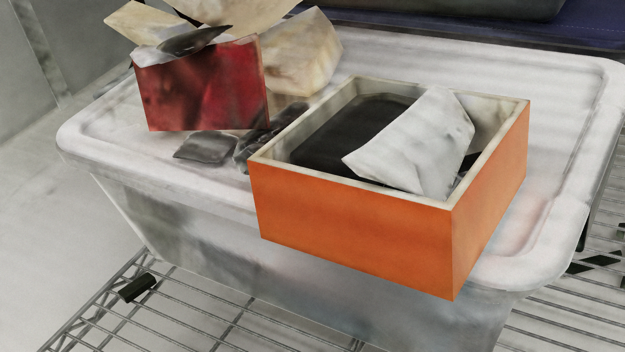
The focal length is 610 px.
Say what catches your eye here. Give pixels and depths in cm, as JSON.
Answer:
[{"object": "paper", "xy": [444, 136], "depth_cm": 38.2}, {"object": "small black block", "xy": [135, 285], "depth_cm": 61.9}, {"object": "orange box", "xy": [390, 218], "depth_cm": 32.6}, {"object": "grey pouch", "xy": [215, 147], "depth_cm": 48.5}]

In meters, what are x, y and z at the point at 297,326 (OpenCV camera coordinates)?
(-0.018, 0.183, 0.736)

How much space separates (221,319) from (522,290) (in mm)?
323

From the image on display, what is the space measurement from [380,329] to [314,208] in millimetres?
184

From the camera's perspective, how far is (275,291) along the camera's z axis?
55.0 centimetres

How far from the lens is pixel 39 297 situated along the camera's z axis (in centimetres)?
83.3

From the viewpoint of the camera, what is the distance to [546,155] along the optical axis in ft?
1.43

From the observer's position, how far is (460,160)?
0.39 meters

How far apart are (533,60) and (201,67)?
0.942 ft

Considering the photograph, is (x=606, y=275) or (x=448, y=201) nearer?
(x=448, y=201)

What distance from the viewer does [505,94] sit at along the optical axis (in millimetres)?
505

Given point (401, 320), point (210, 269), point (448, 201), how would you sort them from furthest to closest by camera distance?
point (210, 269)
point (401, 320)
point (448, 201)

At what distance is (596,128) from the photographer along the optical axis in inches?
17.38

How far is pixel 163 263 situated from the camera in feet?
2.79

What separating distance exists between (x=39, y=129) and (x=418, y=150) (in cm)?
102.2

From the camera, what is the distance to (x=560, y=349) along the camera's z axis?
665 mm

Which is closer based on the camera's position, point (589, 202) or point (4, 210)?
point (589, 202)

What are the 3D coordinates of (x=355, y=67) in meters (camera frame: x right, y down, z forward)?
(0.041, -0.103, 0.577)
